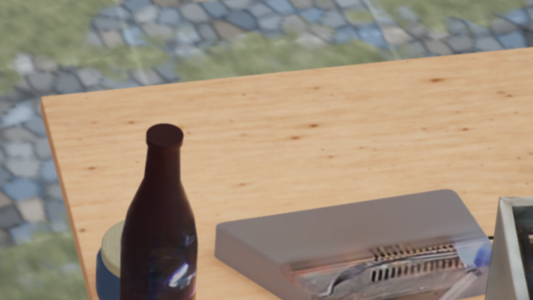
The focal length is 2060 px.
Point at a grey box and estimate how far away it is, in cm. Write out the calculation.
Location: (426, 245)
Edge pixels: (248, 278), (491, 241)
Span in pixels = √((491 − 248)² + (278 − 241)²) = 246 px
Physical span ≈ 21.0 cm
Distance from the camera = focal length × physical span / span in pixels = 2060 × 21.0 / 246 = 175.9 cm
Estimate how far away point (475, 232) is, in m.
1.779
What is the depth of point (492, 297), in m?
1.558
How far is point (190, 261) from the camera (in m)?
1.588
